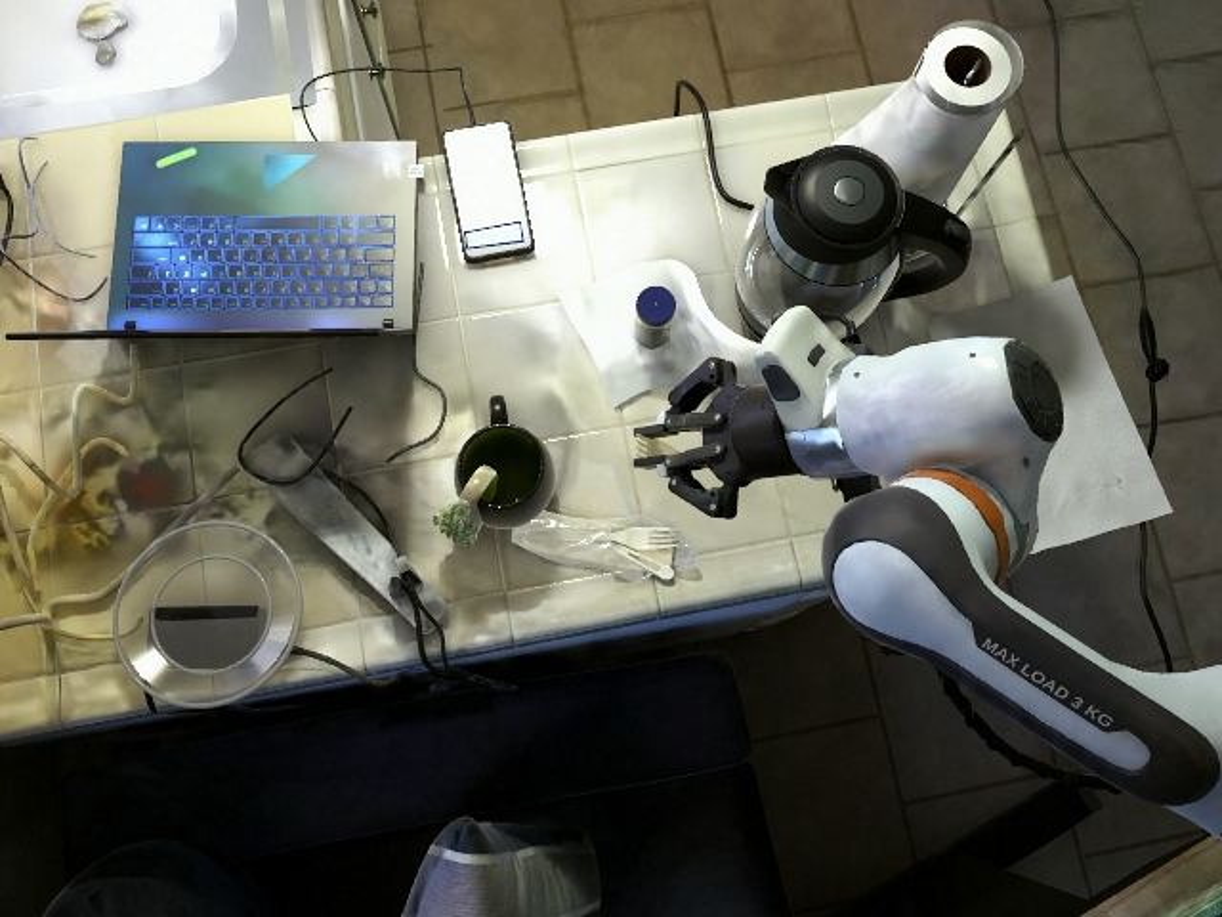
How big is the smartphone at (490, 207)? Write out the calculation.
True size ≈ 16.3 cm
Edge pixels: (475, 124), (500, 259)
Apparent size = √((500 − 475)² + (259 − 124)²) = 137 px
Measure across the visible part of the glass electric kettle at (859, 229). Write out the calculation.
True size ≈ 21.3 cm
Edge pixels: (735, 276), (935, 202)
Apparent size = √((935 − 735)² + (276 − 202)²) = 213 px
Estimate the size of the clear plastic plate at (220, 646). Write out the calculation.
True size ≈ 18.6 cm
Edge pixels: (113, 615), (301, 615)
Apparent size = 301 − 113 = 188 px
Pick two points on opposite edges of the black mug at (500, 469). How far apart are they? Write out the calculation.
True size ≈ 10.7 cm
Edge pixels: (471, 436), (540, 515)
Apparent size = √((540 − 471)² + (515 − 436)²) = 105 px
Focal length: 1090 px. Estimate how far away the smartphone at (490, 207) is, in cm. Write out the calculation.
Depth = focal length × true size / apparent size = 1090 × 16.3 / 137 = 129.7 cm
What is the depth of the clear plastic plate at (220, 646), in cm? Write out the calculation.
Depth = focal length × true size / apparent size = 1090 × 18.6 / 188 = 107.8 cm
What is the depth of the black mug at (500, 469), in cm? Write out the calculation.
Depth = focal length × true size / apparent size = 1090 × 10.7 / 105 = 111.1 cm
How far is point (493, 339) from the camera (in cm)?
120.5
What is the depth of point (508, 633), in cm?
112.6
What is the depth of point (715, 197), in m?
1.25
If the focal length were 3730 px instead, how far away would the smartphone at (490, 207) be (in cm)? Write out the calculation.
Depth = focal length × true size / apparent size = 3730 × 16.3 / 137 = 443.8 cm
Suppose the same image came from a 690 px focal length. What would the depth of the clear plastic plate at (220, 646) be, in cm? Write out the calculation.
Depth = focal length × true size / apparent size = 690 × 18.6 / 188 = 68.3 cm
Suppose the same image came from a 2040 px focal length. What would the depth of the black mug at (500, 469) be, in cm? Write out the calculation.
Depth = focal length × true size / apparent size = 2040 × 10.7 / 105 = 207.9 cm
